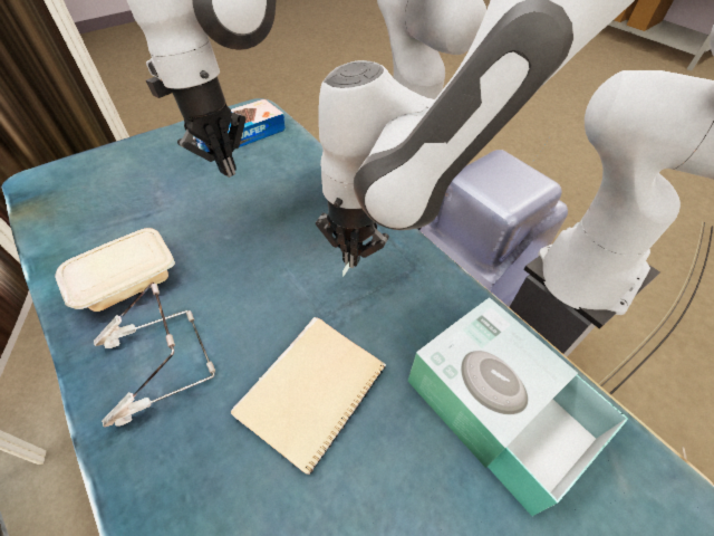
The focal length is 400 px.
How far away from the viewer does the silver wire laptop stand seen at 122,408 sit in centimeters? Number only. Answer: 57.1
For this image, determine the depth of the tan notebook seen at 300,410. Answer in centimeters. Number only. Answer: 61.7
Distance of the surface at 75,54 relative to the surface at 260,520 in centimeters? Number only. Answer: 142.2
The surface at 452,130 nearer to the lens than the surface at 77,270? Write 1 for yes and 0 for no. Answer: 1
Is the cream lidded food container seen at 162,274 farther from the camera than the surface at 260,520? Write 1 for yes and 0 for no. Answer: 1
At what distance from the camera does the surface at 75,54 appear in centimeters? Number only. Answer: 123.6
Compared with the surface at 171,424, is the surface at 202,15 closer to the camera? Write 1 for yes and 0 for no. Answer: 1
